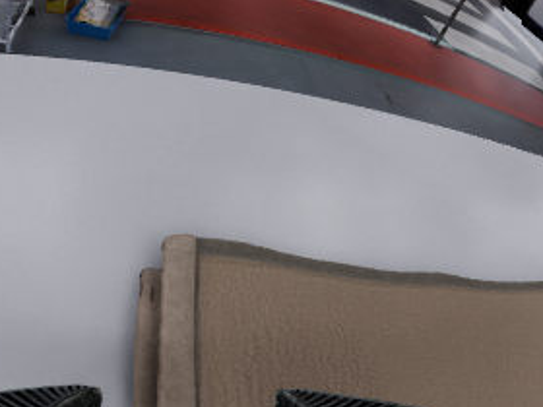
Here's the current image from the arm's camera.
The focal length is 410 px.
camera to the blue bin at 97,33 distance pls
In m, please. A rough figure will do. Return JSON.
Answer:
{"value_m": 1.54}
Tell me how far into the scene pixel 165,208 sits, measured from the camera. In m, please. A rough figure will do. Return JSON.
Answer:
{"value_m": 0.23}
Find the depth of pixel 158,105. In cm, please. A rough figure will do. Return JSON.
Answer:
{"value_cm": 28}
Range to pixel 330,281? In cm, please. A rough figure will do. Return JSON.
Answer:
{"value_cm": 24}
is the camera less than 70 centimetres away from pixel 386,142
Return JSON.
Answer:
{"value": true}
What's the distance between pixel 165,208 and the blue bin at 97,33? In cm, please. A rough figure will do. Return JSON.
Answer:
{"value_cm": 165}
